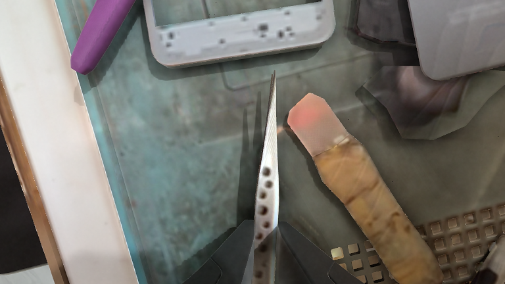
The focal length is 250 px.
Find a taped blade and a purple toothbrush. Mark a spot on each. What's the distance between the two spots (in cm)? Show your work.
Taped blade: pixel (340, 148), depth ≈ 10.5 cm
Purple toothbrush: pixel (91, 33), depth ≈ 9.2 cm
Gap across the image ≈ 10.6 cm
Depth gap = 10.5 − 9.2 = 1.3 cm
Distance = √(gap across the image² + depth gap²) = √(10.6² + 1.3²) = 10.7 cm
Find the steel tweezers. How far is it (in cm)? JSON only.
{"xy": [265, 273], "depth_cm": 10.2}
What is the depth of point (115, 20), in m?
0.092
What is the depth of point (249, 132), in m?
0.109
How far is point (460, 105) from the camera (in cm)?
10.3
